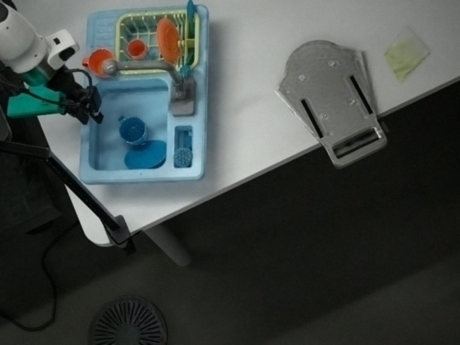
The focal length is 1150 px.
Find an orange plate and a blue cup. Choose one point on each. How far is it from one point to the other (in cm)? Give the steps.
Orange plate: at (171, 51), depth ≈ 242.3 cm
Blue cup: at (132, 129), depth ≈ 246.5 cm
Difference in the image plane ≈ 18.3 cm
Depth difference = 246.5 - 242.3 = 4.2 cm
Straight-line distance = √(difference in the image plane² + depth difference²) = √(18.3² + 4.2²) = 18.8 cm
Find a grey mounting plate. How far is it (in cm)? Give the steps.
Location: (326, 88)
Edges: (304, 43), (360, 159)
Size in the image = √((360 - 304)² + (159 - 43)²) = 129 px
Physical size ≈ 28.6 cm
Distance = focal length × physical size / size in the image = 1150 × 28.6 / 129 = 255.0 cm
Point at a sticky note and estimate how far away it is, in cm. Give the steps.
Location: (405, 55)
Edges: (391, 67), (418, 39)
Size in the image = √((418 - 391)² + (67 - 39)²) = 39 px
Physical size ≈ 8.3 cm
Distance = focal length × physical size / size in the image = 1150 × 8.3 / 39 = 244.7 cm
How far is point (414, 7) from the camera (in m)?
2.439
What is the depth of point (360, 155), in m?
2.354
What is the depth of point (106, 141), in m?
2.473
